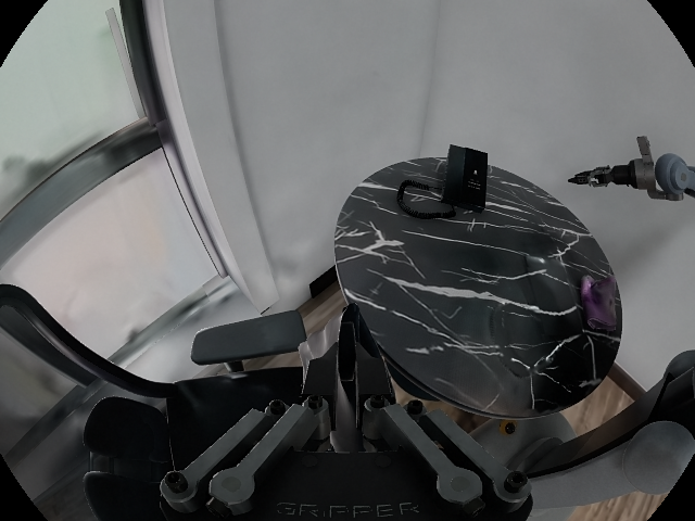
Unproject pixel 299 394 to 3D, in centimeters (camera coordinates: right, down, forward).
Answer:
(-11.6, 32.3, 59.9)

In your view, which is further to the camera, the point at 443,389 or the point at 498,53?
the point at 498,53

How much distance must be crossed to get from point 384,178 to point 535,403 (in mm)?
657

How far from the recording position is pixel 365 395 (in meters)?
0.094

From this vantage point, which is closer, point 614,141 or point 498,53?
point 614,141

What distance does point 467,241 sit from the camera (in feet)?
1.927

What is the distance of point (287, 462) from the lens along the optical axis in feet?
0.192

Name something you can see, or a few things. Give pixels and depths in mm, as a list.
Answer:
- black phone cord (436,215): 623 mm
- purple folded cloth (595,296): 452 mm
- black desk phone (470,188): 653 mm

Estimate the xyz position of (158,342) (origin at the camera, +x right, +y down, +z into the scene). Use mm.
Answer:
(-827, 358, 960)

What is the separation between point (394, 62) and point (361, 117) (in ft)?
0.866

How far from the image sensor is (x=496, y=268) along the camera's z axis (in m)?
0.536

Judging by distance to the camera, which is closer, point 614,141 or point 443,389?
point 443,389

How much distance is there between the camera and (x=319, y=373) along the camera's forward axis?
10.8 centimetres

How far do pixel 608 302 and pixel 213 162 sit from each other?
101.2 centimetres

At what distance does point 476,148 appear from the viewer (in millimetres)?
1077

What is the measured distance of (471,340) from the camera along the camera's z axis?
432mm

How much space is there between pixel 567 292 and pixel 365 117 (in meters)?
0.844

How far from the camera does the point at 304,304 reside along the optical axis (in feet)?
4.304
